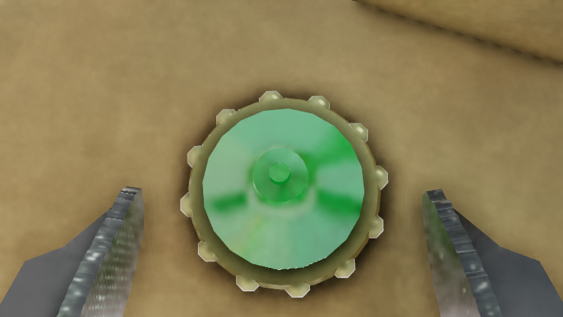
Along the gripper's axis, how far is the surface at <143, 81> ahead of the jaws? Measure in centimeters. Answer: Something like 3.1 centimeters.
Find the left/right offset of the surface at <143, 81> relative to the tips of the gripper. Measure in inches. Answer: Just about 1.4 inches left.
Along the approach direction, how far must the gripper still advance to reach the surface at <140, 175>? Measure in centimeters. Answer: 1.5 centimeters along the approach axis.
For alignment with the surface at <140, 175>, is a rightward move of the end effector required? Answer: No
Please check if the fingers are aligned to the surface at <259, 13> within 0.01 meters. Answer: No
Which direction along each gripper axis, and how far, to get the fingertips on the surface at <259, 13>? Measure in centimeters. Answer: It's 0.6 centimeters left, 3.1 centimeters up and 4.1 centimeters forward.
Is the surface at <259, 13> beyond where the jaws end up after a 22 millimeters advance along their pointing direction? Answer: Yes
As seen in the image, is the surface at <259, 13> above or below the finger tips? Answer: The surface at <259, 13> appears above the finger tips in the image.
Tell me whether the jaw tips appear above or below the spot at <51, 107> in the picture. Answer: In the picture, the jaw tips are below the spot at <51, 107>.
